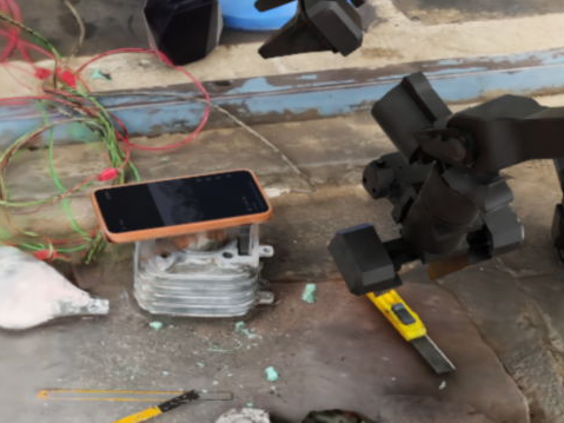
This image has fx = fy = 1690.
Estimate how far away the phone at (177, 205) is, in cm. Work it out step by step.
Real span: about 17.1 cm
Edge pixels: (96, 217), (264, 193)
Apparent span = sqrt((264 - 96)^2 + (217 - 193)^2) = 170 px
Distance from the camera = focal length * real span / apparent span = 1690 * 17.1 / 170 = 170.0 cm
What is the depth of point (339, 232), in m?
1.558
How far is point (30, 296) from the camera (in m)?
1.671
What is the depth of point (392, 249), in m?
1.565
